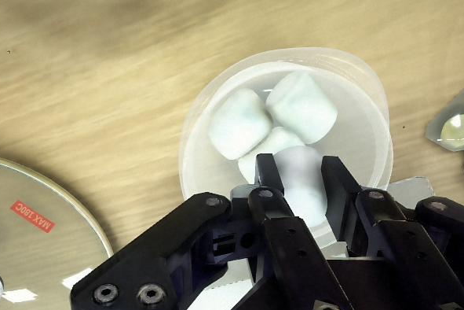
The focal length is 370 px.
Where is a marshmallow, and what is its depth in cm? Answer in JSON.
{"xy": [253, 116], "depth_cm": 18.4}
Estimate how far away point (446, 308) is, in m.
0.073
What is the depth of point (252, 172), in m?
0.189
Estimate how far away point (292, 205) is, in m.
0.158
